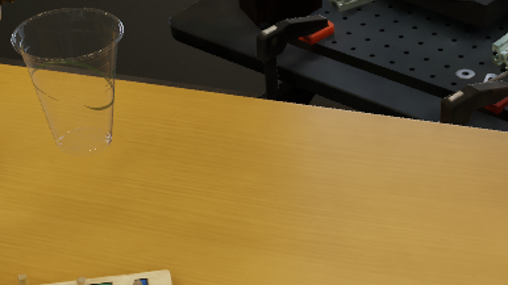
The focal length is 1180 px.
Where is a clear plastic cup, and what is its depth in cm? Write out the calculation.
Pixel: (78, 87)
Opposite edges: (55, 142), (70, 8)
Size in the image = sqrt((70 - 55)**2 + (142 - 8)**2) = 135 px
Actual size ~ 11.9 cm
Depth = focal length * actual size / size in the image = 1180 * 11.9 / 135 = 104.0 cm
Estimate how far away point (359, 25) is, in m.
1.296
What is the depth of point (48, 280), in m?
0.927
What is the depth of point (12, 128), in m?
1.102
